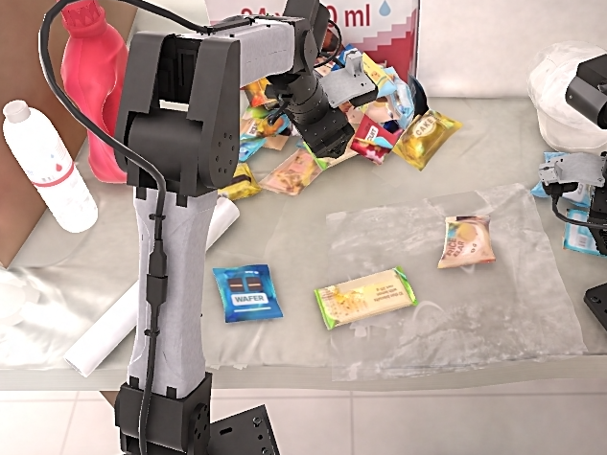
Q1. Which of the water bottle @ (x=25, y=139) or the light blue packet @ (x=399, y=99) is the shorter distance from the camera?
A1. The water bottle.

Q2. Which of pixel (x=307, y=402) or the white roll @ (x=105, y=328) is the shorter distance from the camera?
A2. The white roll @ (x=105, y=328).

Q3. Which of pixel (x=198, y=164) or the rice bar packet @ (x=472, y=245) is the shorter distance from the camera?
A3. Pixel (x=198, y=164).

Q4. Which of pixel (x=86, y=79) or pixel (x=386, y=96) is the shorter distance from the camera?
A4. Pixel (x=86, y=79).

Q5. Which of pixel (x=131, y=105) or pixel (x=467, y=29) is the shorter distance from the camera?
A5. Pixel (x=131, y=105).

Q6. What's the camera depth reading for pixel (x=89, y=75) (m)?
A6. 0.828 m.

